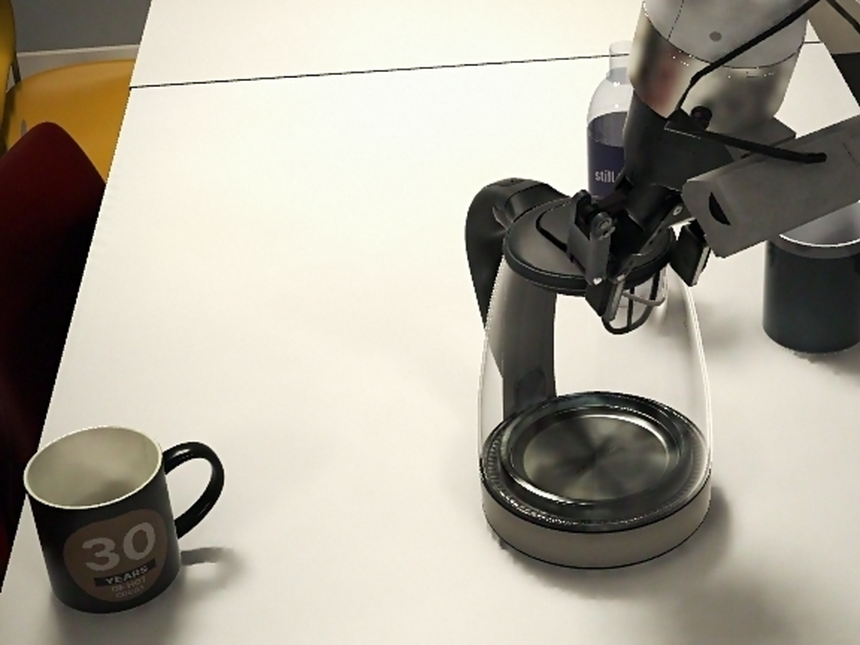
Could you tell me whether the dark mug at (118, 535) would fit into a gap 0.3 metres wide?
Yes.
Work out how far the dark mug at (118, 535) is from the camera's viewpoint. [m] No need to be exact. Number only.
1.10
